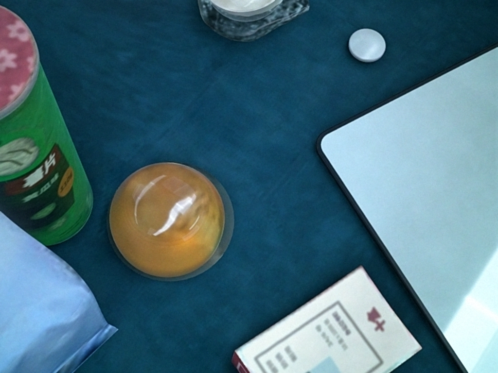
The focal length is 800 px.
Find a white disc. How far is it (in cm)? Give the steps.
Pixel: (365, 46)
Edge pixels: (348, 45), (385, 45)
Size in pixels = 385 - 348 = 37 px
Physical size ≈ 3.0 cm
Depth = focal length · physical size / size in pixels = 800 · 3.0 / 37 = 64.9 cm
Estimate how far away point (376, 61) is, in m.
0.65
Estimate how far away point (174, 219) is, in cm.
53.9
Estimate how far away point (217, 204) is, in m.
0.57
